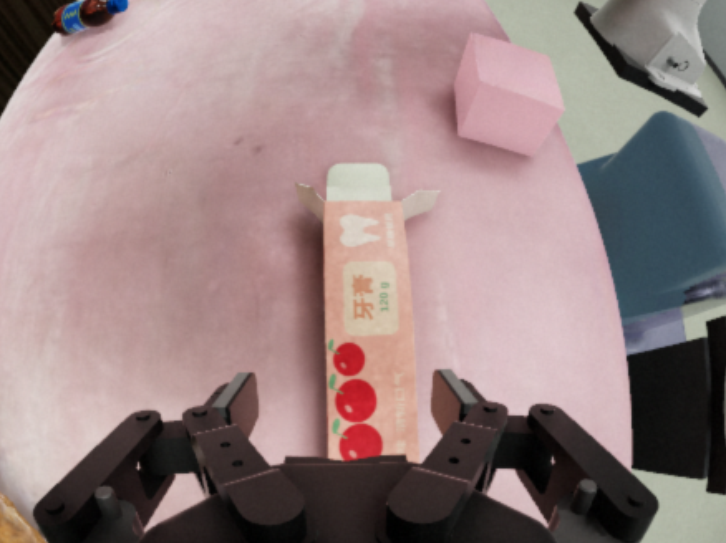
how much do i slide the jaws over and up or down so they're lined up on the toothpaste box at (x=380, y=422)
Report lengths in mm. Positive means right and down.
18, 24

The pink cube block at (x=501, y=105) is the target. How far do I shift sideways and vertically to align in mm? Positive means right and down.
114, -169

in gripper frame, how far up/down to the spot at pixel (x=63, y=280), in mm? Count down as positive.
-42

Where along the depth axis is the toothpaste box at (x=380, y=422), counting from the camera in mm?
167

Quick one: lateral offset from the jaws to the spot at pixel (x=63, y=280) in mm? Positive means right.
-228

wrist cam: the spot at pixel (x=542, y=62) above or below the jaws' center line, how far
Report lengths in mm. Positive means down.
-220

